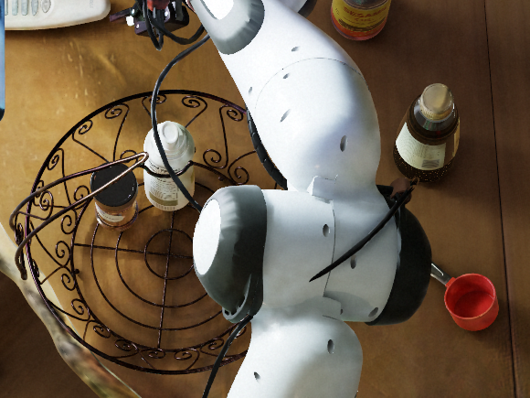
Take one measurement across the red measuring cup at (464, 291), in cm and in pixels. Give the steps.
True size ~ 5.2 cm
Edges: (445, 301), (489, 280)
Size in the image = sqrt((489 - 445)**2 + (301 - 280)**2) = 49 px
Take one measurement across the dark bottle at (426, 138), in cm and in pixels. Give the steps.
True size ~ 6.5 cm
Edges: (397, 131), (457, 146)
Size in the image = sqrt((457 - 397)**2 + (146 - 131)**2) = 62 px
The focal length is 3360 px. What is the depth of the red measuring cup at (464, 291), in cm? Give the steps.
Depth = focal length * true size / size in the image = 3360 * 5.2 / 49 = 356.6 cm
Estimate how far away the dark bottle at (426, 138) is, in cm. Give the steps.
Depth = focal length * true size / size in the image = 3360 * 6.5 / 62 = 352.3 cm
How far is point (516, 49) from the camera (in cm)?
363.9
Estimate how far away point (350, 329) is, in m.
2.993
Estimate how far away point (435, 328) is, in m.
3.558
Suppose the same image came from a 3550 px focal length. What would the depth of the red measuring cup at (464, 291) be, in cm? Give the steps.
Depth = focal length * true size / size in the image = 3550 * 5.2 / 49 = 376.7 cm
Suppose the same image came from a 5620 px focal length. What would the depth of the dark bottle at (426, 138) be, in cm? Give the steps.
Depth = focal length * true size / size in the image = 5620 * 6.5 / 62 = 589.2 cm
